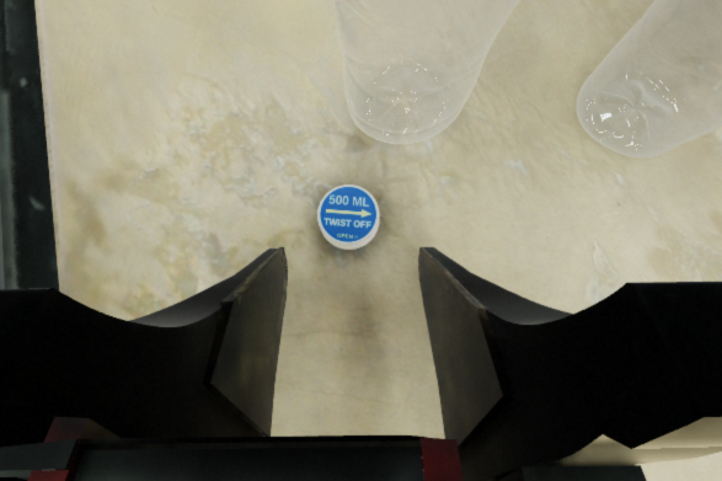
how much distance between gripper fingers and the spot at pixel (693,254)
[cm] A rough figure will do. Tell me briefly. -> My estimate: 17 centimetres.
Project the fingertip-to-spot at pixel (396,265) vector onto the approach axis: how long is it, in cm? A rough figure will do. Tell me briefly. -> Approximately 2 centimetres.
How far is it, along the gripper's heading, from the fingertips to the spot at pixel (349,241), in cm? A rough figure will do. Tell me briefly. -> That'd be 2 centimetres.
Relative to the TCP, is the spot at pixel (396,265) off to the right? Reply YES or NO. -> YES
